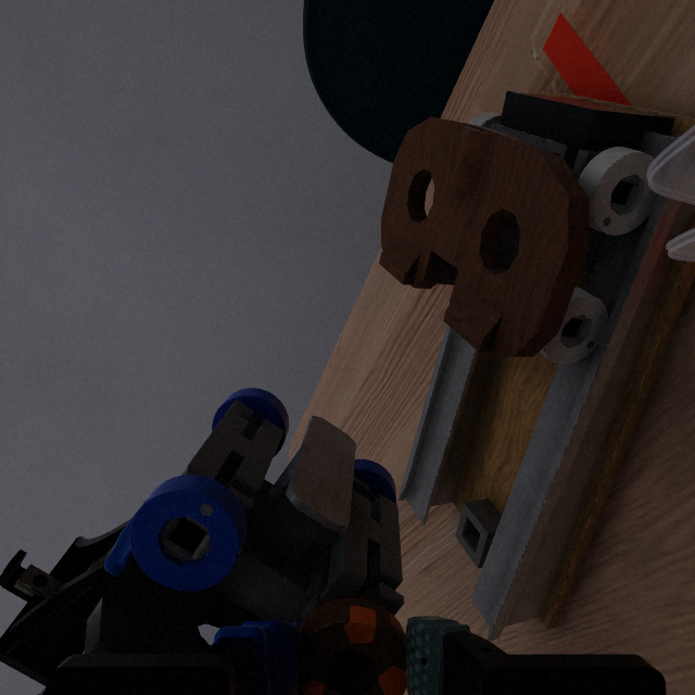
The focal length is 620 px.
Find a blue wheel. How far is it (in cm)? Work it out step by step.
Pixel: (187, 551)
Endpoints: (130, 532), (246, 532)
Apparent size = 246 - 130 = 116 px
Actual size ~ 3.3 cm
Depth = focal length * actual size / apparent size = 620 * 3.3 / 116 = 17.6 cm
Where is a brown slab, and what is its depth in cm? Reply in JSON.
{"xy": [512, 211], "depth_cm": 24.0}
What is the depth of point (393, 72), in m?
0.48
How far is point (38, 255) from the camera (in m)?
1.07
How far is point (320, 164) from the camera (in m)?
1.20
